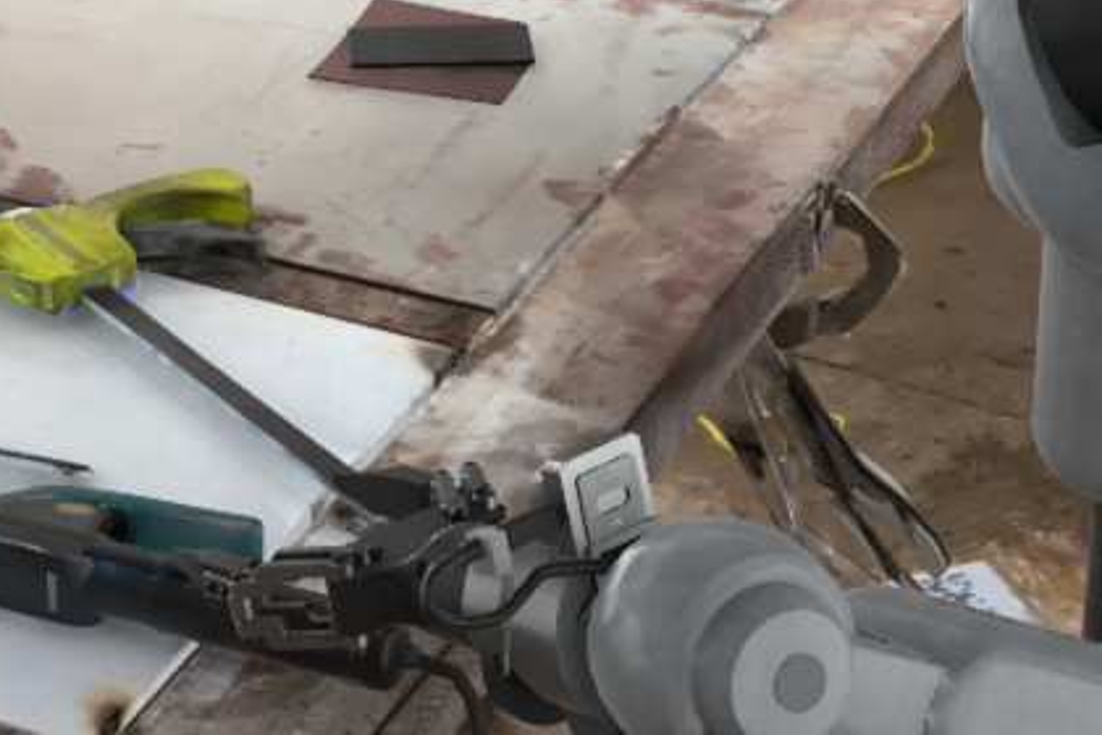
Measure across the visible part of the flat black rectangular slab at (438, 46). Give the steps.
Actual size ~ 11.0 cm
Edges: (349, 48), (532, 44)
Size in the image = sqrt((532 - 349)**2 + (48 - 44)**2) = 183 px
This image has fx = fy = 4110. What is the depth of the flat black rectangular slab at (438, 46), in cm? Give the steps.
Distance = focal length * actual size / size in the image = 4110 * 11.0 / 183 = 247.0 cm
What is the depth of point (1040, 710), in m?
1.525
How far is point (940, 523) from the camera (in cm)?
374.6
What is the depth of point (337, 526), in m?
2.009
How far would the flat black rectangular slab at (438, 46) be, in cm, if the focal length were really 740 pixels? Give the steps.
Distance = focal length * actual size / size in the image = 740 * 11.0 / 183 = 44.5 cm
